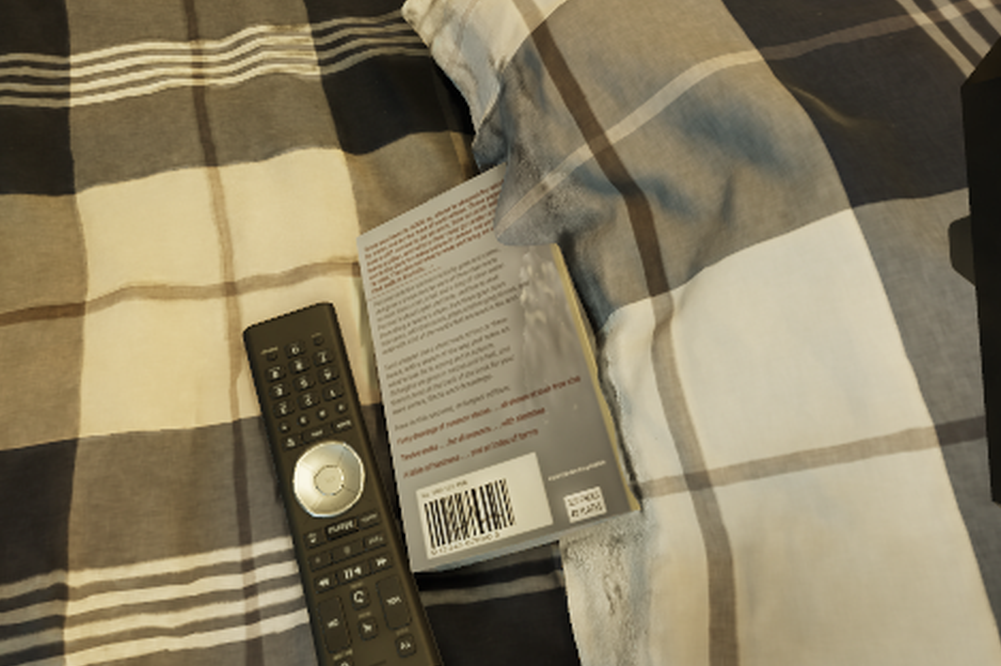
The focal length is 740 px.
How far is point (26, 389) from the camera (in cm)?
36.4
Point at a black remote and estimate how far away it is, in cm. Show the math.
Position in the image: (302, 406)
Opposite edges: (288, 522), (385, 492)
Span in the image = sqrt((385 - 288)**2 + (522 - 492)**2) = 102 px
Actual span ~ 4.6 cm
Distance = focal length * actual span / span in the image = 740 * 4.6 / 102 = 33.4 cm
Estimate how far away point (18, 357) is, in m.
0.375
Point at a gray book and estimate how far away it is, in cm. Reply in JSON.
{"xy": [543, 417], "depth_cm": 31.5}
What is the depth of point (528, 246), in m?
0.343
